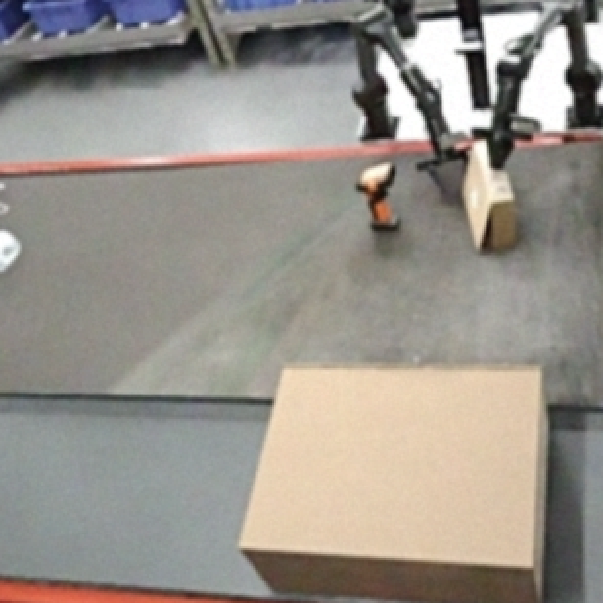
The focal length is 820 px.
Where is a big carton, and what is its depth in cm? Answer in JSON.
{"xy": [427, 439], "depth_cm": 138.0}
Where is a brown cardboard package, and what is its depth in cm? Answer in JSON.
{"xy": [490, 198], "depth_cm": 186.0}
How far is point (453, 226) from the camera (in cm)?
204.5
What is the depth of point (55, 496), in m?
1.673
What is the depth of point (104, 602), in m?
1.523
